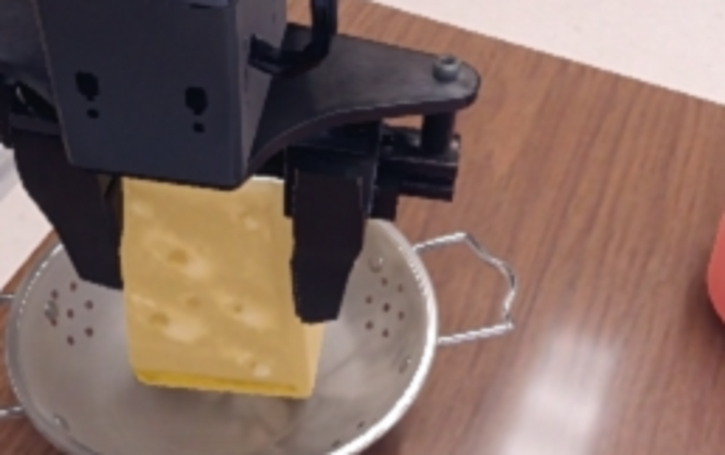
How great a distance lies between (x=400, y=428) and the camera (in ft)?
0.89

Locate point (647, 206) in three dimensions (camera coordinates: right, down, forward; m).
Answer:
(0.101, -0.007, 0.341)

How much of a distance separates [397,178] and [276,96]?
0.03 meters

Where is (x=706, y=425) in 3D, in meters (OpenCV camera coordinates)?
(0.100, 0.058, 0.277)

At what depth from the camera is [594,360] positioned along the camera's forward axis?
29.1 centimetres

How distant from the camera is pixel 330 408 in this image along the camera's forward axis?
26.2 cm

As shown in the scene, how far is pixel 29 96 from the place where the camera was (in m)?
0.19

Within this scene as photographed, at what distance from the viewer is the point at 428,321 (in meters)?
0.25

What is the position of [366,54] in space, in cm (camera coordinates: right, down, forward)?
(0.1, -3.2, 18.9)

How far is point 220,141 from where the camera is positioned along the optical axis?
0.518 ft

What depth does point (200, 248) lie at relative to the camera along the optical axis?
0.721ft

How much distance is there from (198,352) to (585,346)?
12.1cm

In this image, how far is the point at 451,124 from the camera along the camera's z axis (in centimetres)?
19.2

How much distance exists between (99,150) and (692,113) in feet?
0.92

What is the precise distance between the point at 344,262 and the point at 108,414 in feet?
0.28

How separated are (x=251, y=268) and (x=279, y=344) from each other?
23mm

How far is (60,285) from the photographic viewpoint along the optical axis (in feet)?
0.85
